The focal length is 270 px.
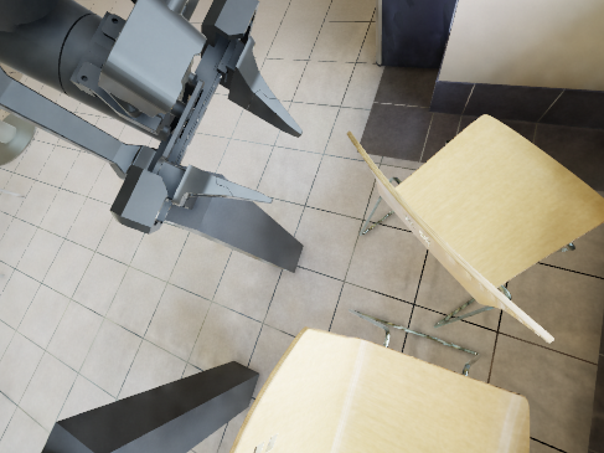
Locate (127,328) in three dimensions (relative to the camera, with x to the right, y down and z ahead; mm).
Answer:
(-931, 542, 1426)

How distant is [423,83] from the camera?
1.378 meters

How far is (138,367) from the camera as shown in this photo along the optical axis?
1341 mm

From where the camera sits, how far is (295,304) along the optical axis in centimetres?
122.3

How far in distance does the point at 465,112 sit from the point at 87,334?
227.0cm

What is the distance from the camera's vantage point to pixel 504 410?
574mm

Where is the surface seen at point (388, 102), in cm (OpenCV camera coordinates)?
(45.5, -64.8, 140.1)

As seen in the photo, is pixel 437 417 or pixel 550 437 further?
pixel 550 437

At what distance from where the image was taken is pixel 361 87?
4.840 feet

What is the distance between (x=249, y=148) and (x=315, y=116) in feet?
1.367

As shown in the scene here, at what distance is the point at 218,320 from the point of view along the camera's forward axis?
130.0 centimetres

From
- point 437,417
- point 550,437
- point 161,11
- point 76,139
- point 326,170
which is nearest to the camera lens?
point 161,11

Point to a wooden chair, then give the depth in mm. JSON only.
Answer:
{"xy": [397, 417], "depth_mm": 638}

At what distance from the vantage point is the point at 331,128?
144.9cm

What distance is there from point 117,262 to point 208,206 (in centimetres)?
132.8

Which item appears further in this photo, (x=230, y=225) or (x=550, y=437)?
(x=550, y=437)

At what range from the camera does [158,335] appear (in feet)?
4.474

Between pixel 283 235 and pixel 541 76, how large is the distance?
3.697 ft
